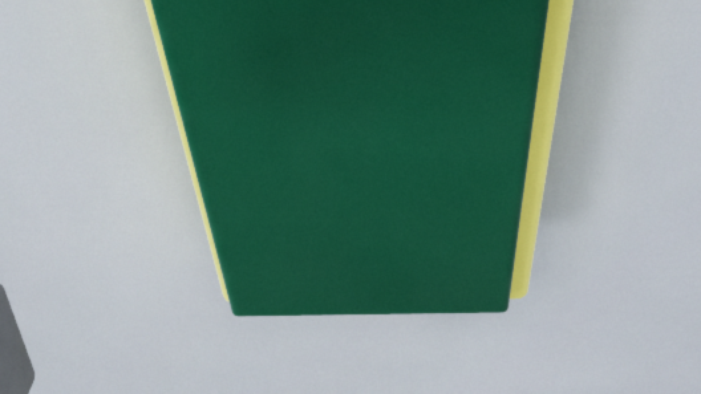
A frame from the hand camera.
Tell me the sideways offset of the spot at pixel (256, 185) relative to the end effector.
left: 2.1 cm

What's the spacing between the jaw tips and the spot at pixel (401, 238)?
5.2 cm

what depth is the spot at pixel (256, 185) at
15.0 cm

